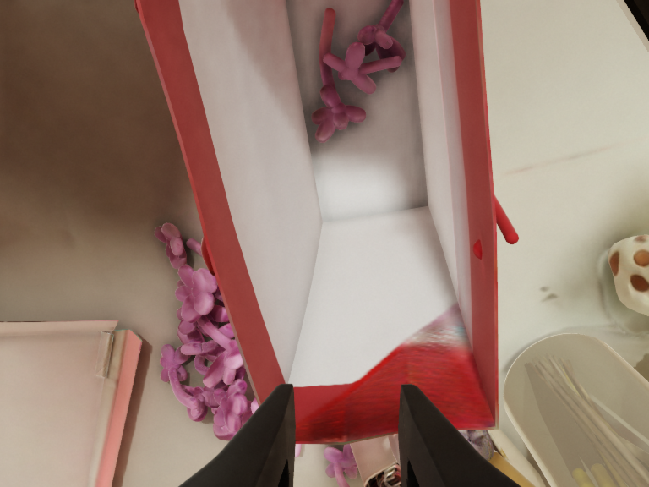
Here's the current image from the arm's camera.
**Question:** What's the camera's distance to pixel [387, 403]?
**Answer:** roughly 18.2 cm

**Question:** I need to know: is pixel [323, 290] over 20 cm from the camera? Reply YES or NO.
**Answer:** YES

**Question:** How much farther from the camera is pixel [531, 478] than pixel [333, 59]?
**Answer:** roughly 8.8 cm

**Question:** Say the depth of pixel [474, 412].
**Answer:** roughly 17.1 cm

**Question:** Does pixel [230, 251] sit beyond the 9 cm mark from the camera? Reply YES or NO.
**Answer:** YES

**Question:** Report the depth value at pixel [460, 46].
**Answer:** roughly 15.2 cm

